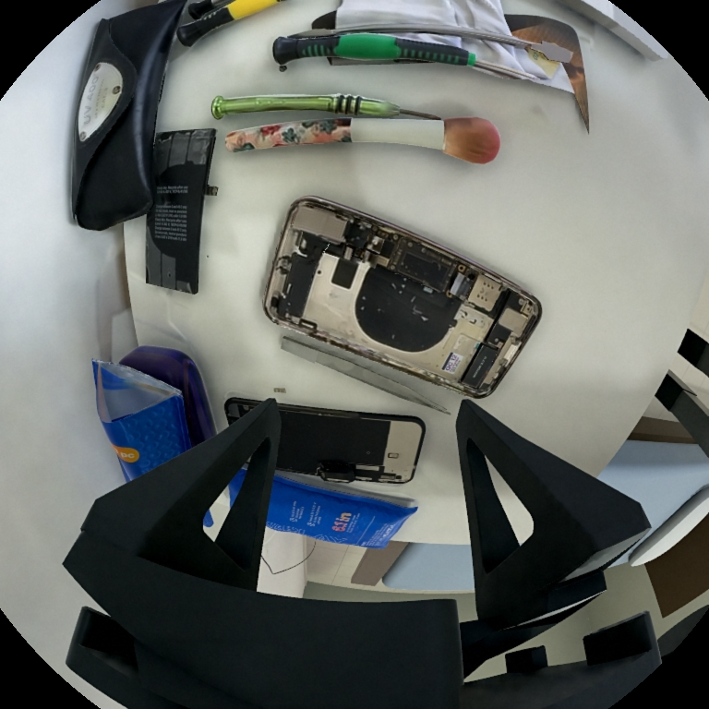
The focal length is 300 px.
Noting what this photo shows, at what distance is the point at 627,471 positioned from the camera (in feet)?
1.907

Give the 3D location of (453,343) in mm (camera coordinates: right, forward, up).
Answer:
(57, 167, 6)

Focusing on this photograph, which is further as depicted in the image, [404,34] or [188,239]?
[188,239]

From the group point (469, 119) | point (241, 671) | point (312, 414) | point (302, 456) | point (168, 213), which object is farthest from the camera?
point (302, 456)

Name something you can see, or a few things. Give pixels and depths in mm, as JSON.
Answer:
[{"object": "black phone battery", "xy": [180, 200], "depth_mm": 137}, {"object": "black glasses case", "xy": [114, 198], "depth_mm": 123}, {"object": "phone housing", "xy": [306, 294], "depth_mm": 161}, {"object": "floral handle brush", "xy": [484, 144], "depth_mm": 98}, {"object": "phone display assembly", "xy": [342, 453], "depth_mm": 218}]

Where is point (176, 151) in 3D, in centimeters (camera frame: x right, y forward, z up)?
(-10.1, 12.3, 11.6)

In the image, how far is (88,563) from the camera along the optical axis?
29 millimetres

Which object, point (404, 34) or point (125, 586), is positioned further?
point (404, 34)

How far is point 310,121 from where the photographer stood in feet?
0.356

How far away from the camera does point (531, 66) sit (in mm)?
83

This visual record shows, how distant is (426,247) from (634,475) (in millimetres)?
1023

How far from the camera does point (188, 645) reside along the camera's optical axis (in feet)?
0.080

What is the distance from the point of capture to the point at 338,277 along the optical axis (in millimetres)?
156

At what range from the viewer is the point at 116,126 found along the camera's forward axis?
0.314 ft

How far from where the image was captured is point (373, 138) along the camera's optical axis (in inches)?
4.38

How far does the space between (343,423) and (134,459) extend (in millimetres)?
139

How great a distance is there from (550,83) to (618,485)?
39.87 inches

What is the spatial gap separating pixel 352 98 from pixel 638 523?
0.579ft
